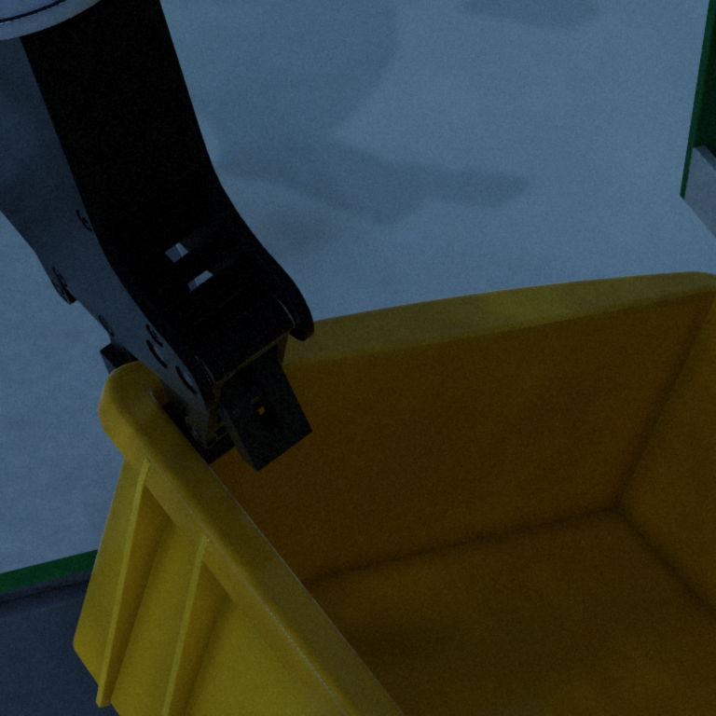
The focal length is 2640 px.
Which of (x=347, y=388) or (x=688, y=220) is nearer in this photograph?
(x=347, y=388)

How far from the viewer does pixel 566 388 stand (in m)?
0.615

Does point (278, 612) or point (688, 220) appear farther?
point (688, 220)

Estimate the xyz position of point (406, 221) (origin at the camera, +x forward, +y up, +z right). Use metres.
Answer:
(0.778, 0.040, 0.014)

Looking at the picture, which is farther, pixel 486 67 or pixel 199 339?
pixel 486 67

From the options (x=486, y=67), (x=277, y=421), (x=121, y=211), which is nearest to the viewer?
(x=121, y=211)

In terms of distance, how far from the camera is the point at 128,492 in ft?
1.771

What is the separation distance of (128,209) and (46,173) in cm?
1.6

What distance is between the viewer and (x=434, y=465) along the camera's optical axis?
605mm

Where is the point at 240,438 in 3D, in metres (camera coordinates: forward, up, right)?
(0.495, -0.015, -0.022)

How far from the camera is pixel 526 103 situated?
823 millimetres

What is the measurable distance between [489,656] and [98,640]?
96 mm

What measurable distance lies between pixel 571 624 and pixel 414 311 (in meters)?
0.090

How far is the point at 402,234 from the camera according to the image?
2.539 ft

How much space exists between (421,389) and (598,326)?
49mm

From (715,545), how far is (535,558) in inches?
1.71

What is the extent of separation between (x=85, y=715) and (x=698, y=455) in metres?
0.159

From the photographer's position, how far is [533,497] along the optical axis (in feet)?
2.093

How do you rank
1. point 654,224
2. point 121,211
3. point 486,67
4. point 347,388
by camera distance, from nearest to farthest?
point 121,211 → point 347,388 → point 654,224 → point 486,67

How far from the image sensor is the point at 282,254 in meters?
0.766

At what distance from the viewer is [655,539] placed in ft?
2.142

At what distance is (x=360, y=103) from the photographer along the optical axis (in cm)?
82.0

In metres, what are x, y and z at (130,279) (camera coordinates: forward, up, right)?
(0.470, 0.014, -0.040)
